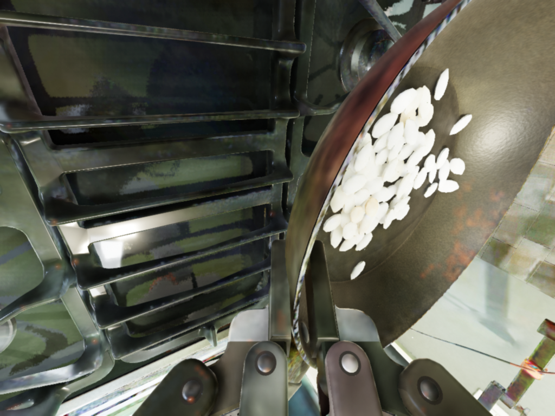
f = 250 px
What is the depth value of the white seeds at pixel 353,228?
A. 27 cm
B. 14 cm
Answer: B. 14 cm
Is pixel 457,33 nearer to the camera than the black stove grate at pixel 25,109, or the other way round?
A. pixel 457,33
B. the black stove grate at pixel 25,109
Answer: A. pixel 457,33
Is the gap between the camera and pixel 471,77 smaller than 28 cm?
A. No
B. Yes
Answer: B. Yes
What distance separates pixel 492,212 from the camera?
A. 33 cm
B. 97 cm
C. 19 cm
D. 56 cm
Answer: C. 19 cm
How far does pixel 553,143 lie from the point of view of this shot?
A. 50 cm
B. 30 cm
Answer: A. 50 cm
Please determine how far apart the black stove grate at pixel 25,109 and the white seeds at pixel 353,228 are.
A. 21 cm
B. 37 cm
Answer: A. 21 cm
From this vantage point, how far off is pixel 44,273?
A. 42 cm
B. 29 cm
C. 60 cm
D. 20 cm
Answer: D. 20 cm
